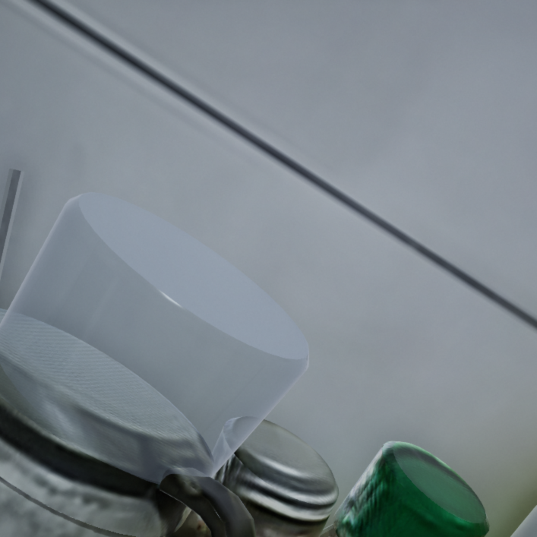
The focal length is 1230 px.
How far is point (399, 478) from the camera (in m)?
0.34
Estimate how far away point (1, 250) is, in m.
0.32
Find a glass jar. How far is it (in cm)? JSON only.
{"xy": [20, 508], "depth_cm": 28.4}
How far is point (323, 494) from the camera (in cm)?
32.4
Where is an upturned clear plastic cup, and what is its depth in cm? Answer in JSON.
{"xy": [187, 365], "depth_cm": 27.2}
